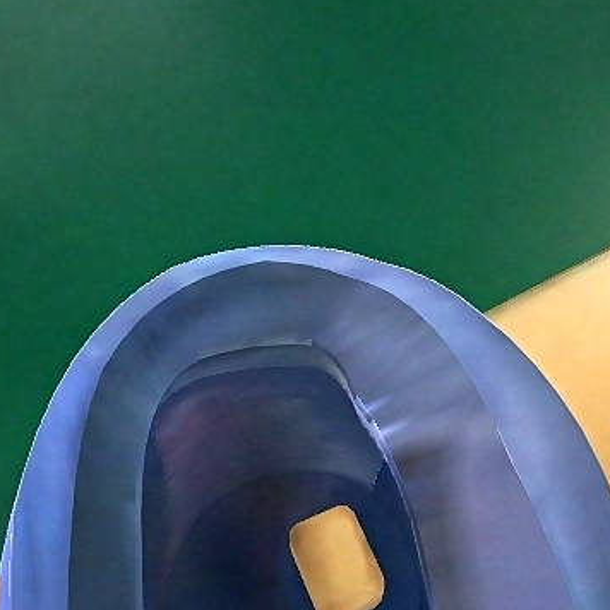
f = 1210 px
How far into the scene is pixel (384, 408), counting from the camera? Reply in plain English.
Pixel (384, 408) lies at roughly 10.9 cm from the camera.
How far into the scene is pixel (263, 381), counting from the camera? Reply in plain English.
Pixel (263, 381) lies at roughly 15.1 cm from the camera.
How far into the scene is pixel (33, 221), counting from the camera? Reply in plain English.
Pixel (33, 221) lies at roughly 46.8 cm from the camera.
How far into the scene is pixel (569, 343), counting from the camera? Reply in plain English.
Pixel (569, 343) lies at roughly 41.2 cm from the camera.
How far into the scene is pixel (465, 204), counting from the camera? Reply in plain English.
Pixel (465, 204) lies at roughly 45.9 cm from the camera.
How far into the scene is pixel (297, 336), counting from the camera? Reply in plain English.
Pixel (297, 336) lies at roughly 11.6 cm from the camera.
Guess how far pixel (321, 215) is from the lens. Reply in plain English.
Along the camera's viewing axis, pixel (321, 215) is 46.1 cm out.
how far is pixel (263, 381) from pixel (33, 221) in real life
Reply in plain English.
The direct distance between pixel (33, 221) and pixel (263, 381) works out to 33.6 cm.
